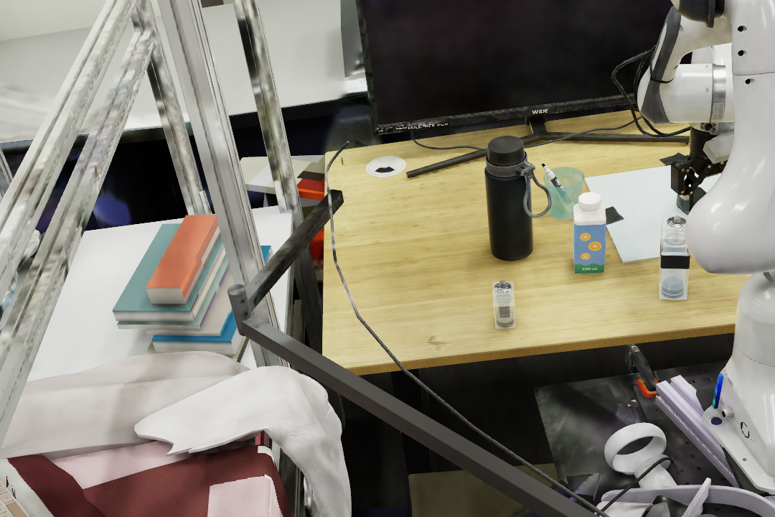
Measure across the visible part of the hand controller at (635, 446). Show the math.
Real size ≈ 8.9 cm
Edge pixels: (610, 466), (660, 429)
Size in pixels = √((660 − 610)² + (466 − 429)²) = 62 px
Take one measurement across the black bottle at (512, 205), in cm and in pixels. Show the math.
Real size ≈ 12.0 cm
Edge pixels: (487, 208), (551, 203)
Size in pixels = √((551 − 487)² + (208 − 203)²) = 64 px
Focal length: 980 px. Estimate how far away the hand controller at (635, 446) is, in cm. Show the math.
Depth = focal length × real size ÷ size in pixels = 980 × 8.9 ÷ 62 = 140.7 cm
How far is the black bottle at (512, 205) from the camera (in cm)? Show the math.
Depth = focal length × real size ÷ size in pixels = 980 × 12.0 ÷ 64 = 183.8 cm
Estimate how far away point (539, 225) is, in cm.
193.1
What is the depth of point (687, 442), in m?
1.452
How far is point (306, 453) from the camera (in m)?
1.449
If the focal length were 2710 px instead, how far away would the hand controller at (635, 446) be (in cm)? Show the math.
Depth = focal length × real size ÷ size in pixels = 2710 × 8.9 ÷ 62 = 389.0 cm
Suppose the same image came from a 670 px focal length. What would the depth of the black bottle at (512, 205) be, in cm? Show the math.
Depth = focal length × real size ÷ size in pixels = 670 × 12.0 ÷ 64 = 125.6 cm
